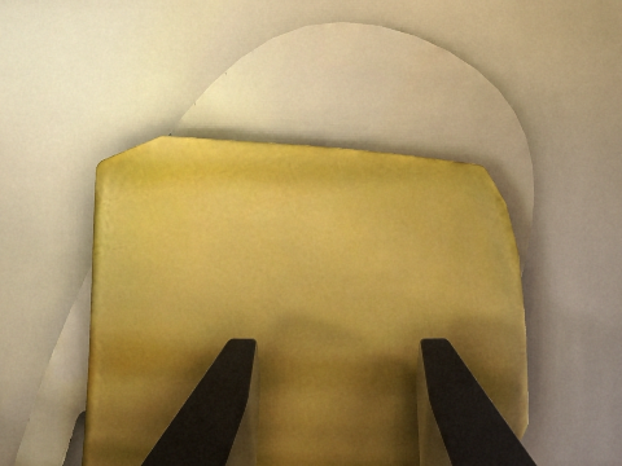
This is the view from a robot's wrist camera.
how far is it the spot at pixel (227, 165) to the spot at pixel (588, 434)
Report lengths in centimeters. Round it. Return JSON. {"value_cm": 8}
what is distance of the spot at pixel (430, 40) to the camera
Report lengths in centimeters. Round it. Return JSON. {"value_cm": 15}
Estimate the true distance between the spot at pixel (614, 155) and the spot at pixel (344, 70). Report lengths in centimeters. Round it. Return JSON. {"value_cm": 5}
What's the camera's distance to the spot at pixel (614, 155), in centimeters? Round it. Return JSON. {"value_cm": 15}
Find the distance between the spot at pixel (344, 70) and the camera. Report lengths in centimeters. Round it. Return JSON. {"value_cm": 14}
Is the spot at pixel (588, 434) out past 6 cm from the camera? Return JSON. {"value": true}
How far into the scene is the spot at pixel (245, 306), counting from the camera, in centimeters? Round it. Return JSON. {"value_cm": 14}
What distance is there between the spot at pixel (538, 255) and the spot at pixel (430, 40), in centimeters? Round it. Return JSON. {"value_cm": 4}
